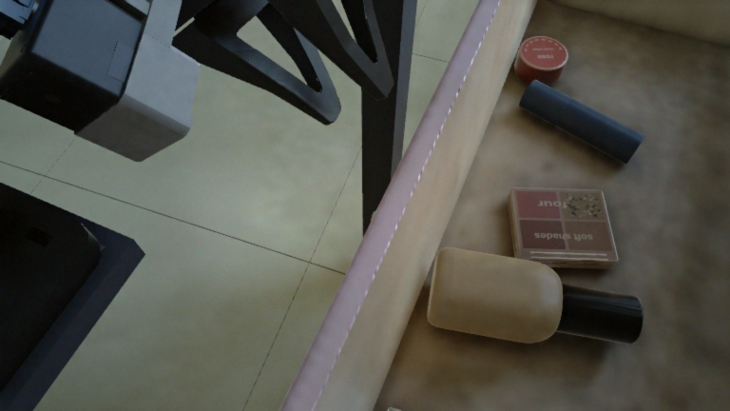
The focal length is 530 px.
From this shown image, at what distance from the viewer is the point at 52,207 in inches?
7.52

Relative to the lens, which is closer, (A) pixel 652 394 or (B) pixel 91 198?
(A) pixel 652 394

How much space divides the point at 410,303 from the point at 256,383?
2.183ft

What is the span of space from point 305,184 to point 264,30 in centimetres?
48.3

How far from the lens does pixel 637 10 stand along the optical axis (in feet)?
1.418

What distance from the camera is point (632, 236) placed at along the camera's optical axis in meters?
0.337

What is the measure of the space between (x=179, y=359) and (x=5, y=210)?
796 mm

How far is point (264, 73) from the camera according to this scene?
0.229 m

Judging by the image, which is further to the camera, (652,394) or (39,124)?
(39,124)

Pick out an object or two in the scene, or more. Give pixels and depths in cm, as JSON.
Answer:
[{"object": "beige foundation bottle", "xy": [483, 296], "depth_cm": 27.4}, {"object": "eyeshadow palette", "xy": [585, 237], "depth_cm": 32.4}, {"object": "navy blue tube", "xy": [548, 105], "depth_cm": 37.0}, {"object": "round red blush jar", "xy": [529, 79], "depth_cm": 40.0}]

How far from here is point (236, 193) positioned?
3.533ft

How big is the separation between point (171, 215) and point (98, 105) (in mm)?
958

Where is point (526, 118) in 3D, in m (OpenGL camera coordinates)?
(0.119, 0.064, -0.388)

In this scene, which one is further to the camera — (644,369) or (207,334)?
(207,334)

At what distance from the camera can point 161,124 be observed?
153 millimetres

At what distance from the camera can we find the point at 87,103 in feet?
0.478

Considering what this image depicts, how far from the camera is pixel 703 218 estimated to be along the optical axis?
0.343m

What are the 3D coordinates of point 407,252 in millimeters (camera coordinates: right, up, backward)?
(20, -22, -245)
